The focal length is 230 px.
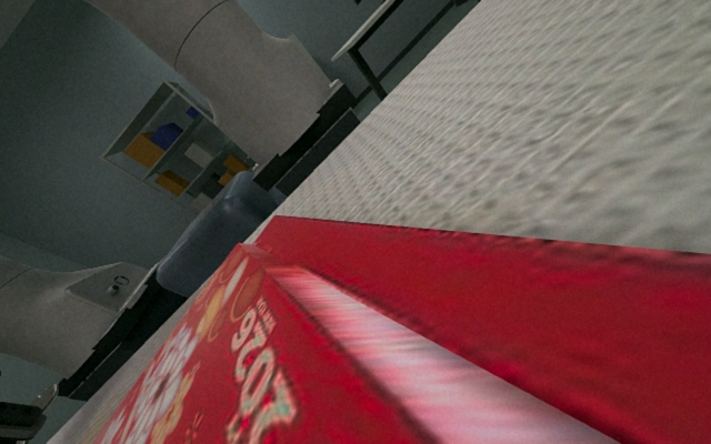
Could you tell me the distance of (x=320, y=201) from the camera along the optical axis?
162 mm

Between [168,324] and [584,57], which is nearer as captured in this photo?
[584,57]

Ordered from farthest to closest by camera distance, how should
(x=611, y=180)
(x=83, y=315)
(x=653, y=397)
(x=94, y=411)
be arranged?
(x=83, y=315) → (x=94, y=411) → (x=611, y=180) → (x=653, y=397)

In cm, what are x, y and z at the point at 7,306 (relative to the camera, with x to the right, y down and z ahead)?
(-48.6, 11.9, 32.0)

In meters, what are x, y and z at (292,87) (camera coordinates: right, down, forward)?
(-0.076, -0.163, 0.278)

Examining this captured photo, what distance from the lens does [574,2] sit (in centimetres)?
10.4

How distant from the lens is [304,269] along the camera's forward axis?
10.7 centimetres

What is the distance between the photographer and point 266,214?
1.265 ft

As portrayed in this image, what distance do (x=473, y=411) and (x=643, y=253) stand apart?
0.04 m

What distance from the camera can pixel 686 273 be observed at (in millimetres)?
34

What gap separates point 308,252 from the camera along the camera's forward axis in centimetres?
11.4

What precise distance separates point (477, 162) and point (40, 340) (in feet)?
1.95

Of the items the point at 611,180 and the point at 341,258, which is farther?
the point at 341,258

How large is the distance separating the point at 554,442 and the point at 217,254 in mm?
420

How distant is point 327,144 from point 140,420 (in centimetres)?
28.0

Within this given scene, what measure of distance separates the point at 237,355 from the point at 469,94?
15.3cm

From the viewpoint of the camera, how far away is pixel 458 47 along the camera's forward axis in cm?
16.6

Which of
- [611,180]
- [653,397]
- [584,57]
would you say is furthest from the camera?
[584,57]

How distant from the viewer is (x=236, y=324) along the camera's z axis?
0.09 meters

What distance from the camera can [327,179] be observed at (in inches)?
7.12

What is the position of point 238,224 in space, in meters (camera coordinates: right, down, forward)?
(-0.182, 0.004, 0.357)

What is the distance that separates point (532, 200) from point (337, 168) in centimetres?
13.9

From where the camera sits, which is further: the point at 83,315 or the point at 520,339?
the point at 83,315
